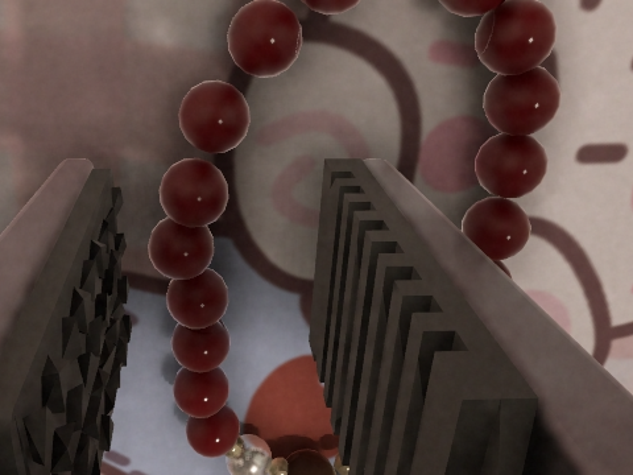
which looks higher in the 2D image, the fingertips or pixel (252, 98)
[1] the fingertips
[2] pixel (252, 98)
[2] pixel (252, 98)
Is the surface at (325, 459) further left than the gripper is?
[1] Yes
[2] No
[2] No
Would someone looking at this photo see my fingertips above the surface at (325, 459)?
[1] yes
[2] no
[1] yes
